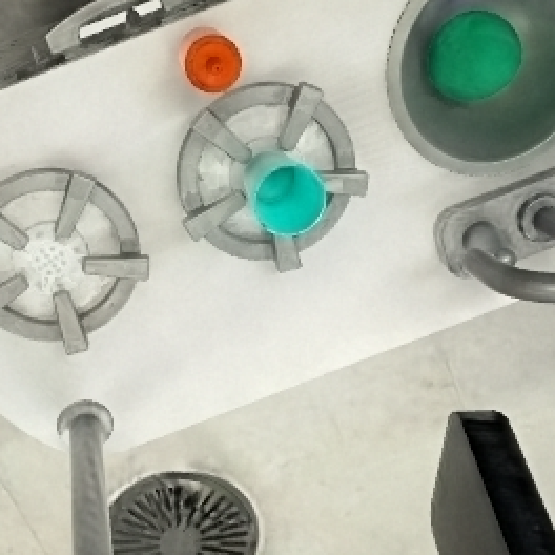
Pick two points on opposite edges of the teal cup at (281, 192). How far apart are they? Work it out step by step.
Real size ≈ 4.8 cm
Edge pixels: (252, 207), (317, 174)
Size in pixels = √((317 - 252)² + (207 - 174)²) = 73 px
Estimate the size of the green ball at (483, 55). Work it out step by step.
Real size ≈ 6.7 cm
Edge pixels: (429, 55), (522, 55)
Size in pixels = 522 - 429 = 93 px
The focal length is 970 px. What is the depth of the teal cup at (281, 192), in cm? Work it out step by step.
Distance from the camera = focal length · real size / size in pixels = 970 · 4.8 / 73 = 63.8 cm
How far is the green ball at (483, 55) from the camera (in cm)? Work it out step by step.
Distance from the camera = focal length · real size / size in pixels = 970 · 6.7 / 93 = 69.9 cm
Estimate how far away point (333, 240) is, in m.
0.746
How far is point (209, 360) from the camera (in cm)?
77.0
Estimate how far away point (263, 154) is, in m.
0.689
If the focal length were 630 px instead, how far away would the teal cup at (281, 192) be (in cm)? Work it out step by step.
Distance from the camera = focal length · real size / size in pixels = 630 · 4.8 / 73 = 41.4 cm
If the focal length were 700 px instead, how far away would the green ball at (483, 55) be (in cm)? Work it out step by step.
Distance from the camera = focal length · real size / size in pixels = 700 · 6.7 / 93 = 50.4 cm
